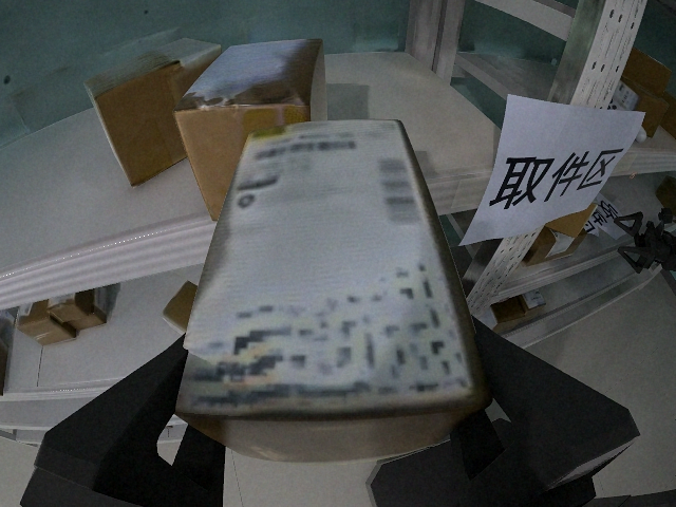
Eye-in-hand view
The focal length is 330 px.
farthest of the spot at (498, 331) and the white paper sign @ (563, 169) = The spot at (498, 331).
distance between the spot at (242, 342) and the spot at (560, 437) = 0.07 meters.
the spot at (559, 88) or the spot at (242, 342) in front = The spot at (242, 342).
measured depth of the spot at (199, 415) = 0.07 meters.
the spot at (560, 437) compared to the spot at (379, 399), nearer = The spot at (560, 437).
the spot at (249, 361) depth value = 0.07 meters.
